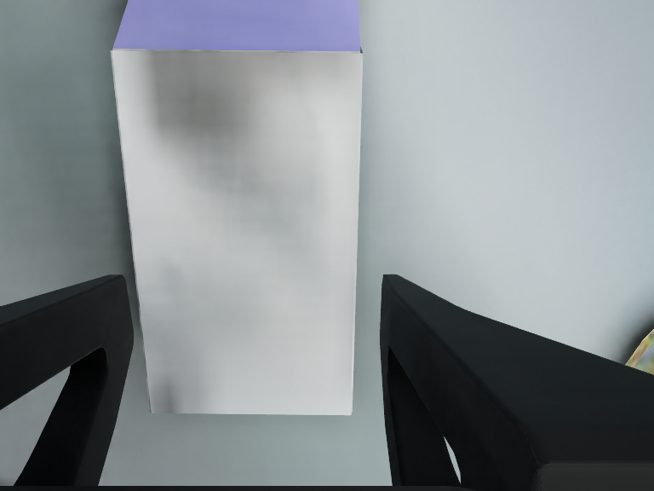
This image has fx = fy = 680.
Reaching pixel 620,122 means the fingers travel 3.5 inches to the right, 0.6 inches up and 2.6 inches forward.
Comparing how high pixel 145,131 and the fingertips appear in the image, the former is higher.
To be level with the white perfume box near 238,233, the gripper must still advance 1.3 inches.
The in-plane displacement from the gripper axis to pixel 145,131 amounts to 1.0 inches to the left and 0.9 inches up.
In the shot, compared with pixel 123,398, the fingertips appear higher.
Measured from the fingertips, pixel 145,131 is 1.9 inches away.
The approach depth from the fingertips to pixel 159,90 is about 1.4 inches.
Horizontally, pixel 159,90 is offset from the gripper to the left.
